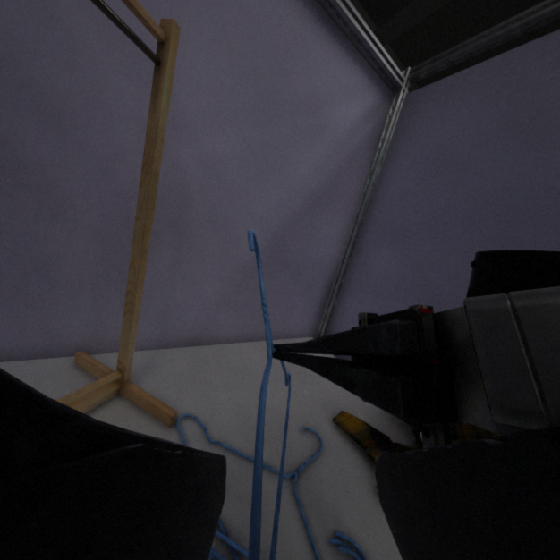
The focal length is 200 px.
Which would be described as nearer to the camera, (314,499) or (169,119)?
(314,499)

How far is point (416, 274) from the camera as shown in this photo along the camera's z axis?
0.597 m

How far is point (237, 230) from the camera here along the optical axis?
566 millimetres

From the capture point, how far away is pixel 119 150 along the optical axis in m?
0.402

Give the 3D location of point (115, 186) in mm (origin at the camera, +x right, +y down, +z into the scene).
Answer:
(-330, -188, 415)

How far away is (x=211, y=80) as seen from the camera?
1.442ft

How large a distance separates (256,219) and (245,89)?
290mm

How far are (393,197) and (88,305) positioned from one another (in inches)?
35.41

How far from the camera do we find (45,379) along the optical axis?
1.273 feet

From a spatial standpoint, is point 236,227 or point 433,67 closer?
point 236,227

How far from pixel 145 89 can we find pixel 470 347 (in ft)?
1.994

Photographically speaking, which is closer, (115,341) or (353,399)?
(115,341)

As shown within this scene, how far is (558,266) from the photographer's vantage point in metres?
0.124

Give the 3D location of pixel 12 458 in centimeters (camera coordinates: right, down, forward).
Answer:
(-2.2, 1.4, 1.7)

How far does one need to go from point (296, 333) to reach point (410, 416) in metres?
0.723

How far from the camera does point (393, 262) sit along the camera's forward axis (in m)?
0.658

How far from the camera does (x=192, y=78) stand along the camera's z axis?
0.424 m
